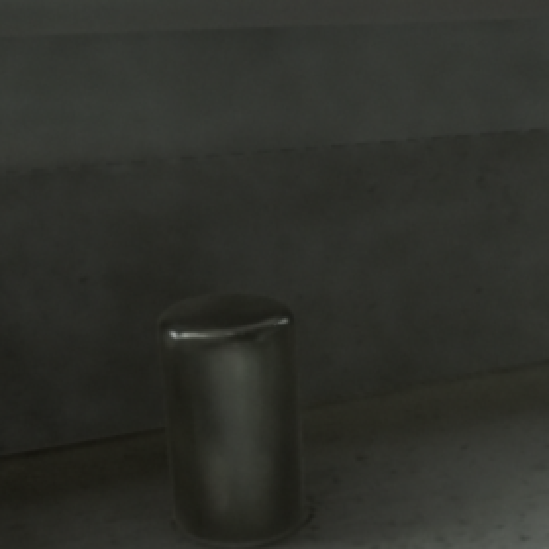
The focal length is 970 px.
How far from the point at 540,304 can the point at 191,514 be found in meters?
0.187

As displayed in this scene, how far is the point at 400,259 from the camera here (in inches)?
15.26

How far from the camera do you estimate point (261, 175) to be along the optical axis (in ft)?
1.186

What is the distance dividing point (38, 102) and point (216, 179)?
2.64 inches

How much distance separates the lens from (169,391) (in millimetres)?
296

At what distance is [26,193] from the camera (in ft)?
1.116

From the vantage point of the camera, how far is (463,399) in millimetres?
390

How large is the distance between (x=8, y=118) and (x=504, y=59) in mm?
189

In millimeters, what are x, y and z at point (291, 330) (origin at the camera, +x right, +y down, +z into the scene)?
(5, 17, 294)

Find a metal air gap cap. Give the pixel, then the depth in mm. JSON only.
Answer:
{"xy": [234, 349], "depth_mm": 282}

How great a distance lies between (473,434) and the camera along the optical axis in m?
0.360

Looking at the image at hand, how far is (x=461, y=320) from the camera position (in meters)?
0.404

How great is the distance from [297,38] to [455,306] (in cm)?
13.0

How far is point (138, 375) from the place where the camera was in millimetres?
371

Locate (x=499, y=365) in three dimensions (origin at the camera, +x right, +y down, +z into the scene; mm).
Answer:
(97, 39, 415)
